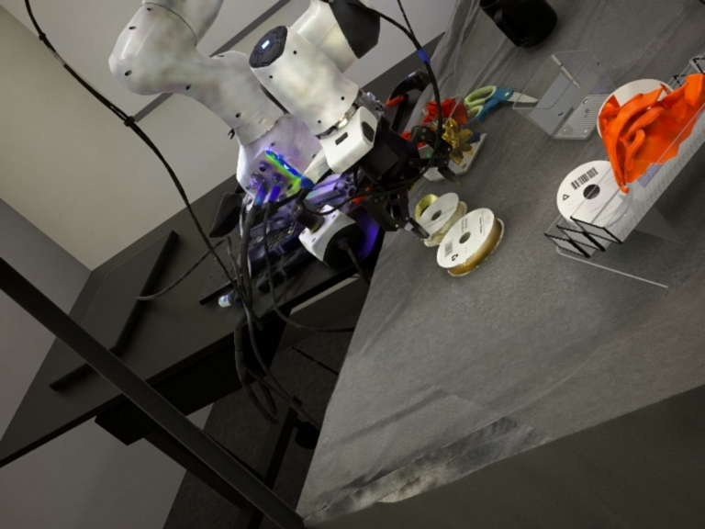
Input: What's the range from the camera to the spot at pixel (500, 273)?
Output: ~5.2 ft
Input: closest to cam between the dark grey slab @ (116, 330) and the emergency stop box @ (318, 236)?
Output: the emergency stop box
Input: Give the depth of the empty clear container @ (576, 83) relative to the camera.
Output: ~5.3 ft
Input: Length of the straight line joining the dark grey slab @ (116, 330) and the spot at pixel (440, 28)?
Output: ~3.2 ft
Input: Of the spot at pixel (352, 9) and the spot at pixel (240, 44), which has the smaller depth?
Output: the spot at pixel (352, 9)
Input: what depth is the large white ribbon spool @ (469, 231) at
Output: ~5.5 ft
